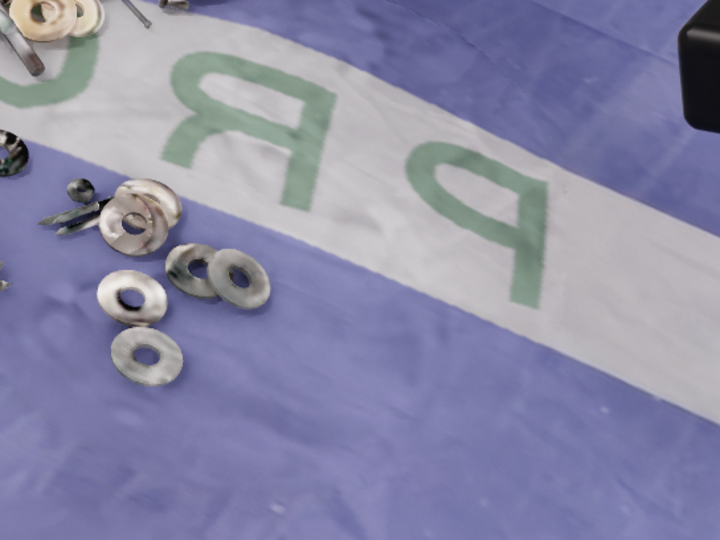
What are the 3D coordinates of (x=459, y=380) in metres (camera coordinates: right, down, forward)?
(0.024, 0.026, 0.684)

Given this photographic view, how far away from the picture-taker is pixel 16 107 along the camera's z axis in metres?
0.70

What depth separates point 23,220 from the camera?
26.77 inches

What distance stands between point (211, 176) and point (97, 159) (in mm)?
28

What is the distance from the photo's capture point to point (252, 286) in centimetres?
68.1

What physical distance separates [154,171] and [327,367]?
68mm

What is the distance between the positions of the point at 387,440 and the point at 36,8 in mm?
151

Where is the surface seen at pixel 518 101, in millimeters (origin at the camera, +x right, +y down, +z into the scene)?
(41, -44, 756)

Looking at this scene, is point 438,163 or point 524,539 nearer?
point 524,539

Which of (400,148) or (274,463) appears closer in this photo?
(274,463)

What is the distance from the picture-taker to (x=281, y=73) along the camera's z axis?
738 mm

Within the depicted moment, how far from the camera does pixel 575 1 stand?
2.588 feet

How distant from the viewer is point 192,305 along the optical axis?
677 millimetres

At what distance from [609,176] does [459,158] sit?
4.1cm

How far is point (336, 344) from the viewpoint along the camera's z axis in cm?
68.1

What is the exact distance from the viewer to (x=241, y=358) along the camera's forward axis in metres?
0.67
